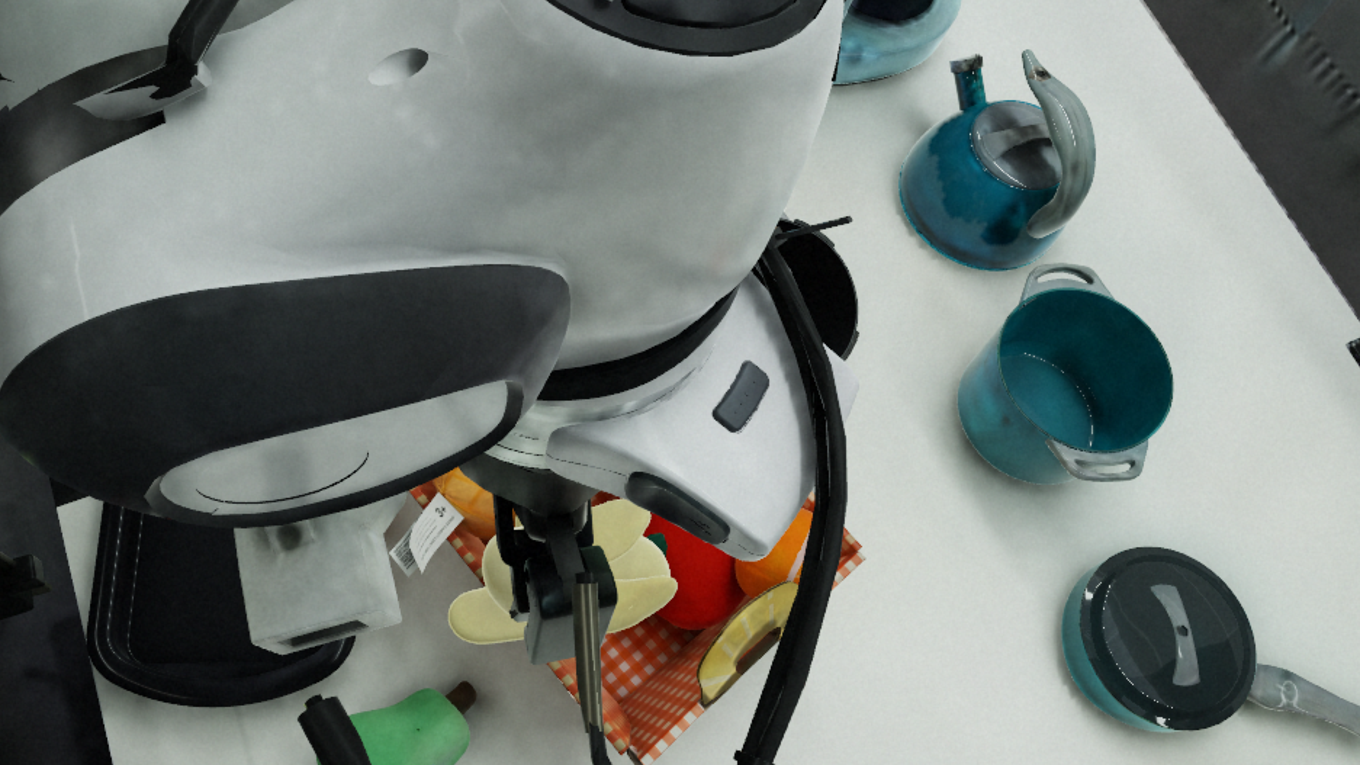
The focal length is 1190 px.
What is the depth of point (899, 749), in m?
0.73
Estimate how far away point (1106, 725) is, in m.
0.74
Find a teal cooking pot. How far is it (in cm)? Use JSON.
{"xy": [1080, 401], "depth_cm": 83.1}
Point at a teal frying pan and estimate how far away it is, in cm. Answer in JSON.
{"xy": [1296, 693], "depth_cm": 73.7}
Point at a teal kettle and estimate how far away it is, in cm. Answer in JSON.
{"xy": [983, 222], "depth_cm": 83.2}
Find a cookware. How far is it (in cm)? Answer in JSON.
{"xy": [1144, 656], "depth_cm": 72.7}
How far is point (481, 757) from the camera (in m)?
0.70
